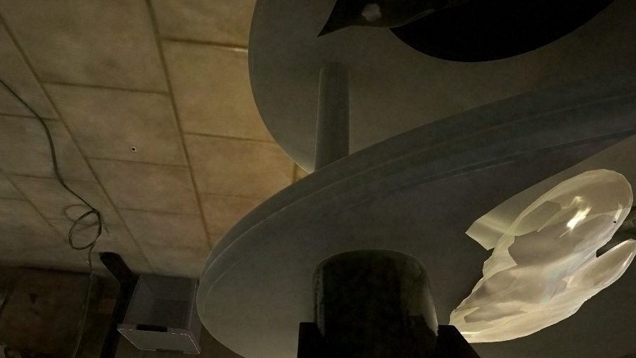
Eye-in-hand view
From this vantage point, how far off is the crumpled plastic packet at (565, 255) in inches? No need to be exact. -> roughly 5 in
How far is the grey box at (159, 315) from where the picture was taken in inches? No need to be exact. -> roughly 76 in
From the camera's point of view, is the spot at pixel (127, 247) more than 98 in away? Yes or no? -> no
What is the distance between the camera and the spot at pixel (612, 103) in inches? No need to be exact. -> roughly 5 in
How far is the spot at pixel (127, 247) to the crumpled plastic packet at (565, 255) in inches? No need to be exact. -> roughly 74 in
